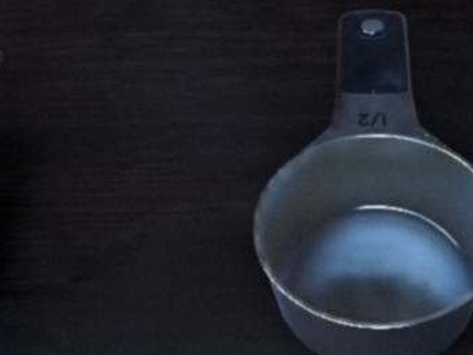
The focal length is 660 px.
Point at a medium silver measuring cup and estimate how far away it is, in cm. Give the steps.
Position in the image: (340, 261)
Endpoints: (257, 253), (453, 152)
Size in pixels = sqrt((453 - 257)^2 + (253 - 152)^2) = 220 px
Real size: about 7.0 cm
Distance = focal length * real size / size in pixels = 660 * 7.0 / 220 = 21.0 cm
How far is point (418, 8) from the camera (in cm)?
31.5
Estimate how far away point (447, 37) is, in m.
0.300
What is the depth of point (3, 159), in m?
0.269
